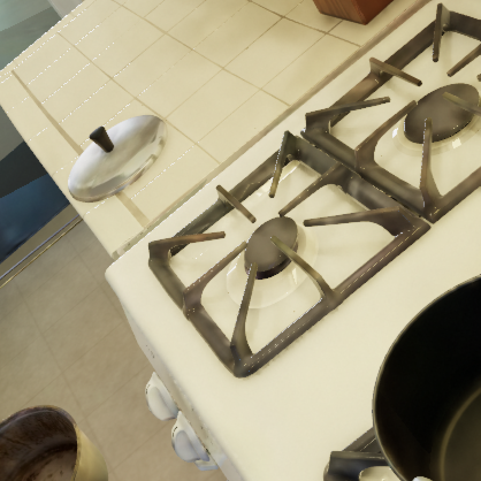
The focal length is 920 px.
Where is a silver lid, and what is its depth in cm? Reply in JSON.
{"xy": [104, 176], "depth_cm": 120.4}
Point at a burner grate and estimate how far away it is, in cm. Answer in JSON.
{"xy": [237, 357], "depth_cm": 84.4}
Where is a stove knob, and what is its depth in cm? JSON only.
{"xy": [160, 394], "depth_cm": 97.3}
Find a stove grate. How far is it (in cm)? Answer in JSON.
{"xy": [364, 155], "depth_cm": 94.4}
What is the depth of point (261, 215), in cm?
103.0
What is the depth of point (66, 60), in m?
1.587
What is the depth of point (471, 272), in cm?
78.5
